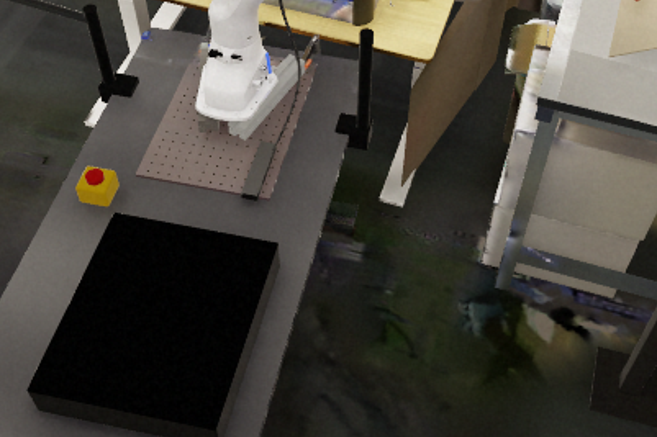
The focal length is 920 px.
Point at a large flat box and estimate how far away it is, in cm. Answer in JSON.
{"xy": [154, 370], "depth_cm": 172.7}
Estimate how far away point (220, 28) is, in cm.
208.8
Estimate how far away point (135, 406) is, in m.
1.680
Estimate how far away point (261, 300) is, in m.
1.854
